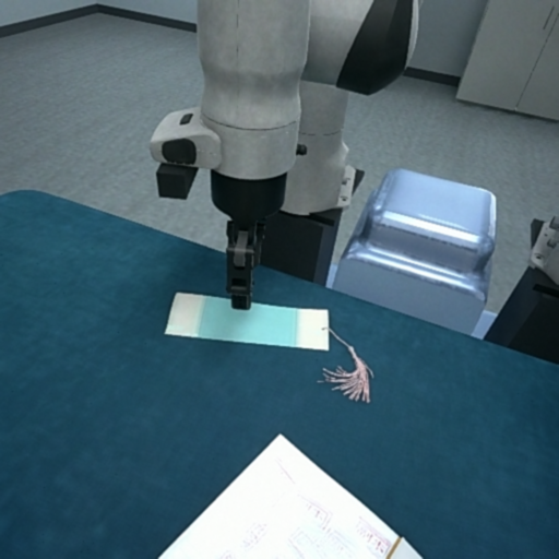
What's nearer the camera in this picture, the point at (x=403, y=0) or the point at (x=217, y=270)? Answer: point at (x=403, y=0)
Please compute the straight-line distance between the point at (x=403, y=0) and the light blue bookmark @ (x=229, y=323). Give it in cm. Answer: 39.3
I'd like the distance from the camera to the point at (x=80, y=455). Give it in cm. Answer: 42.8
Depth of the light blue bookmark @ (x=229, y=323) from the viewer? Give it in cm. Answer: 56.7
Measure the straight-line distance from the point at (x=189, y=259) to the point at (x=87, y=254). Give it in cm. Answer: 14.9
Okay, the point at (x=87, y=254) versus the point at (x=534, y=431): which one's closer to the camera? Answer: point at (x=534, y=431)
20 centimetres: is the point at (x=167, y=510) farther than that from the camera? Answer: Yes.
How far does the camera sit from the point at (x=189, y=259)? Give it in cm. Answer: 65.9
